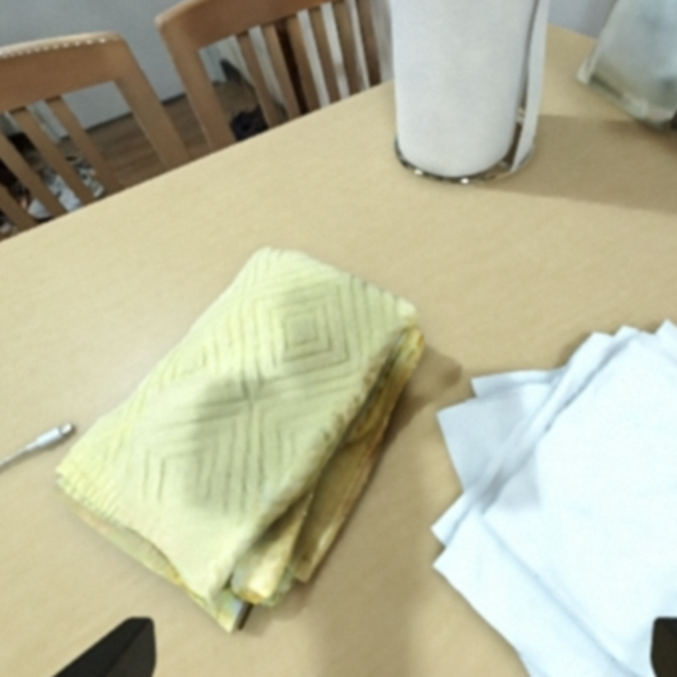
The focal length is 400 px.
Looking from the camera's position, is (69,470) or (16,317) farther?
(16,317)

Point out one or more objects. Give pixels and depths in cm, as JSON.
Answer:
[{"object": "yellow towel", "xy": [314, 399], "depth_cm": 27.5}, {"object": "wooden chair", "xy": [195, 19], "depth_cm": 56.9}]

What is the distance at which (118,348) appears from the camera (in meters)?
0.37

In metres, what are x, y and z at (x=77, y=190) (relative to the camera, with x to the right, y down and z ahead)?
(-0.396, -0.244, 0.658)

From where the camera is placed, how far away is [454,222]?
1.259 feet

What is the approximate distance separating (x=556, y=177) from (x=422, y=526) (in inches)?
14.44

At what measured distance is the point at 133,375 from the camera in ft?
1.17

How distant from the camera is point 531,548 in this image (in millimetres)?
227

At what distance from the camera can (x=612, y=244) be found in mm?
336

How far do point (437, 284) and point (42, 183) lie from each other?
626 mm

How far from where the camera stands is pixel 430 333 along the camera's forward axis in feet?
1.06

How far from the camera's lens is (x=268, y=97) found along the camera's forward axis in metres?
0.69

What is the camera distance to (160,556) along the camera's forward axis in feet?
0.84

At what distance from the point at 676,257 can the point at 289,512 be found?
37.2 centimetres

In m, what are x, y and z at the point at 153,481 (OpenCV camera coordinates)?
(-0.104, 0.079, 0.262)

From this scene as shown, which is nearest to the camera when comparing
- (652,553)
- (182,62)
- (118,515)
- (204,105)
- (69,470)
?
(652,553)

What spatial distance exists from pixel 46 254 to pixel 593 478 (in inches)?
21.28

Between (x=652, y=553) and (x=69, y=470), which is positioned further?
(x=69, y=470)
